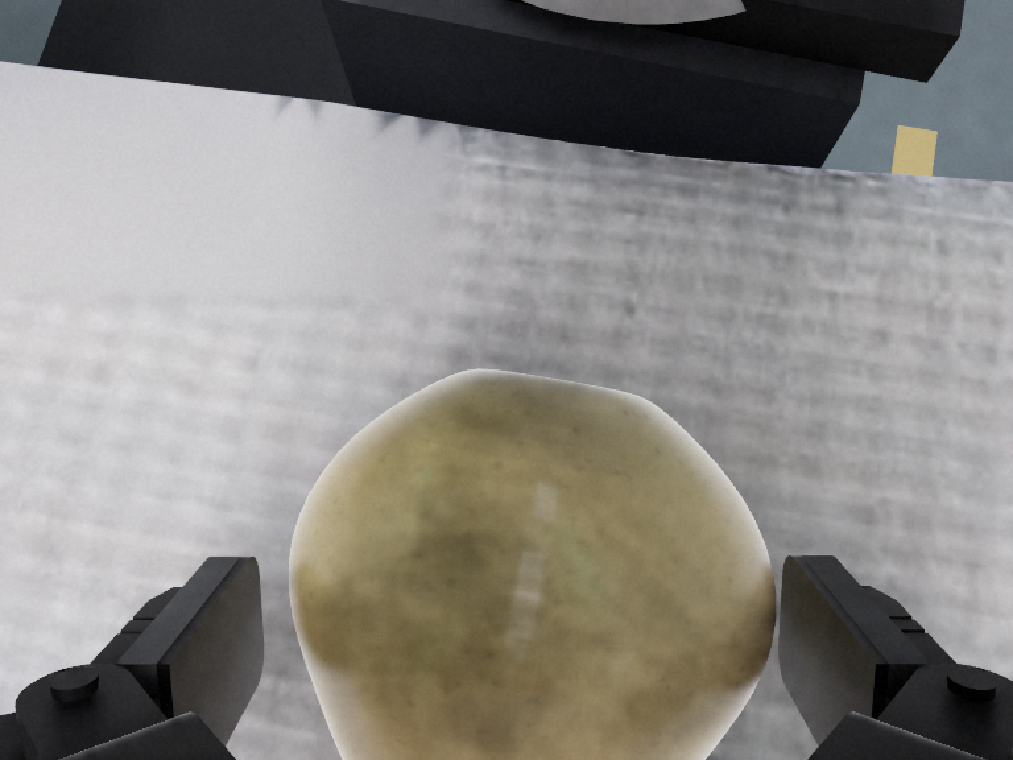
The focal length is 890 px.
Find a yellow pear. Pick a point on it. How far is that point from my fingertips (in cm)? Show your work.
Where the fingertips would meet: pixel (519, 595), depth ≈ 15.2 cm
Yellow pear: pixel (522, 527), depth ≈ 11.5 cm
Ahead = object depth − fingertip depth = 11.5 − 15.2 = -3.7 cm
Right of the fingertips ≈ 0.0 cm
Down from the fingertips ≈ -1.8 cm
Total distance = √(ahead² + right² + down²) = √((-3.7)² + 0.0² + (-1.8)²) = 4.1 cm
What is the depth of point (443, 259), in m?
0.208
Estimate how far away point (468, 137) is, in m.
0.219
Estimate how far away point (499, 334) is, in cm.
20.3
